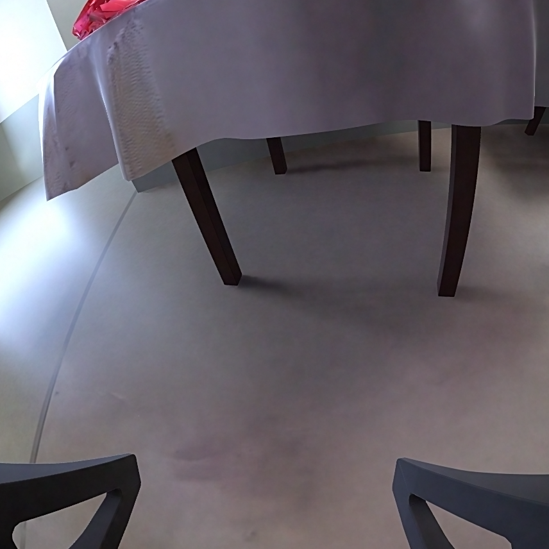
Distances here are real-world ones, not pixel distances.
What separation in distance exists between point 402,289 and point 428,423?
42.0cm

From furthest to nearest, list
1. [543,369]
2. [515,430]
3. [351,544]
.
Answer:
[543,369] > [515,430] > [351,544]

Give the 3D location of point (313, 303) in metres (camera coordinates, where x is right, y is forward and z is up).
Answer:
(0.123, 0.959, -0.089)

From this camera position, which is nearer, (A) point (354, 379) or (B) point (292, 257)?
(A) point (354, 379)

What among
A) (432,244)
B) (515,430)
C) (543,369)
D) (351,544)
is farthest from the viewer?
(432,244)

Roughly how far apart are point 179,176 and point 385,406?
0.798 m

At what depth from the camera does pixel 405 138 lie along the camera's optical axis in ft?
4.987

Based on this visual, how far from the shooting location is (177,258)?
1.266m

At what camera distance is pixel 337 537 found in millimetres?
508

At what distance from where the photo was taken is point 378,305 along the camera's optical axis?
0.894 m

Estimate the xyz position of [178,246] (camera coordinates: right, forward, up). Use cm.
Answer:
(-42.3, 132.2, 12.1)

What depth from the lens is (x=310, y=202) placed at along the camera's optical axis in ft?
4.271

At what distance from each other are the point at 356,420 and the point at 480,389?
1.107ft

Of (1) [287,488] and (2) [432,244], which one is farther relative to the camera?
(2) [432,244]

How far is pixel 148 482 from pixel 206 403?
0.295 m

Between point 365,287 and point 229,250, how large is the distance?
45.2 cm

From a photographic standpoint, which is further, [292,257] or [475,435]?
[292,257]

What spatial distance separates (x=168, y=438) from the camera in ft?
2.488

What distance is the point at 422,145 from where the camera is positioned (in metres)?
1.175

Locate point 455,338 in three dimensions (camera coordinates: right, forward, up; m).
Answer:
(0.502, 0.754, -0.181)

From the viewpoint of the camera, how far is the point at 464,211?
62.4cm

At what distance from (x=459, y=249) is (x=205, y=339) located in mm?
792

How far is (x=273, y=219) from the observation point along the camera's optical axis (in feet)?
4.212
